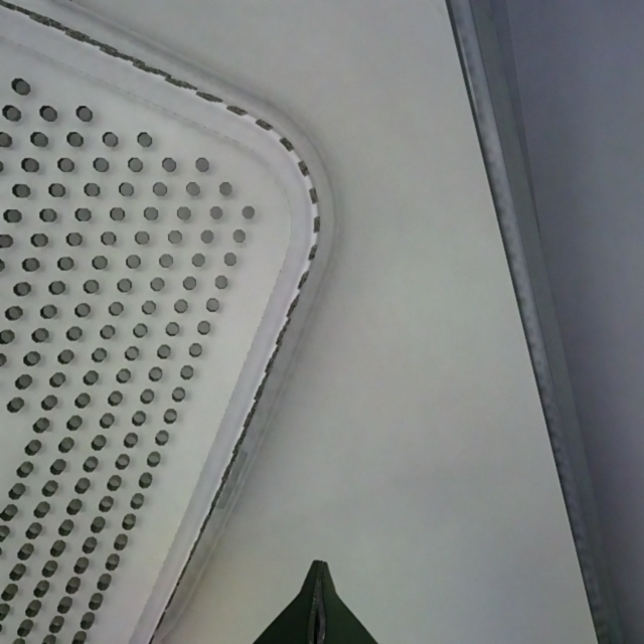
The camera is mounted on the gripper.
Tell me the distance between the camera and pixel [428, 460].
303 mm
Tell me the distance between the camera and the white plastic basket at pixel [285, 196].
175 mm
Tell me the distance between the camera and pixel [52, 32].
162 mm
Tell me the distance between the camera and pixel [48, 42].
157 mm
Tell me the distance between the camera and pixel [574, 583].
340 mm
